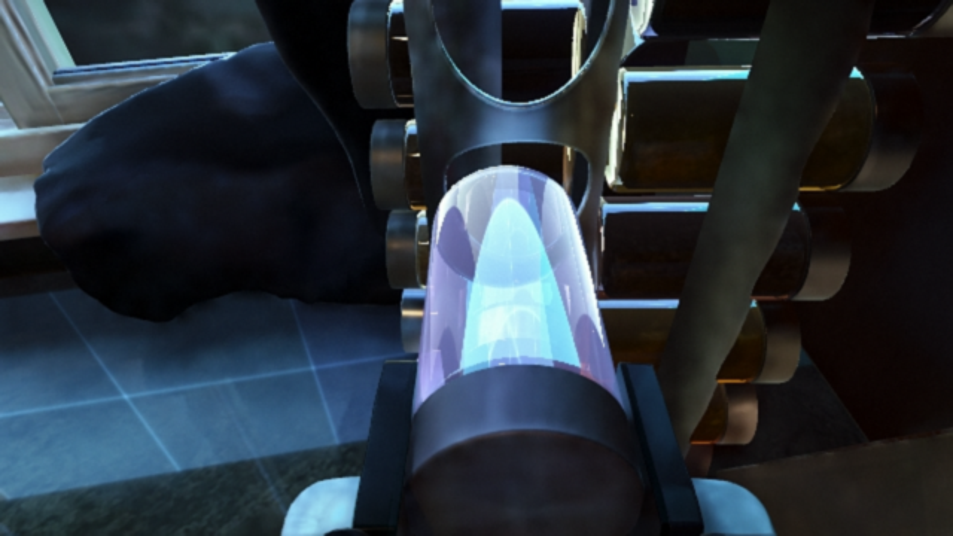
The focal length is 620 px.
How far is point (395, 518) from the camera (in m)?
0.096
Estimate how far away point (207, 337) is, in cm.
45.3
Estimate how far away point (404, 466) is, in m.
0.104
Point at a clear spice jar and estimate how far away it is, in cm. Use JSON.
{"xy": [532, 271], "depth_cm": 13.0}
